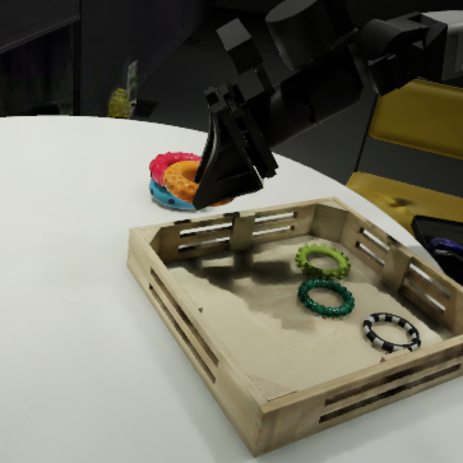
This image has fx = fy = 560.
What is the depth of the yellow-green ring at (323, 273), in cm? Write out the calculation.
Real size ≈ 6.9 cm
Edges: (294, 258), (350, 265)
Apparent size = sqrt((350 - 294)^2 + (265 - 258)^2) = 56 px
Distance from the camera = focal length * real size / apparent size = 560 * 6.9 / 56 = 69.0 cm
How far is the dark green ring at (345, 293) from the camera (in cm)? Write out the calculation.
Real size ≈ 6.3 cm
Edges: (298, 290), (354, 306)
Apparent size = sqrt((354 - 298)^2 + (306 - 290)^2) = 58 px
Distance from the camera = focal length * real size / apparent size = 560 * 6.3 / 58 = 60.8 cm
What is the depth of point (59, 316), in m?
0.57
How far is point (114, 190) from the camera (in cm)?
83.0
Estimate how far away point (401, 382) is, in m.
0.51
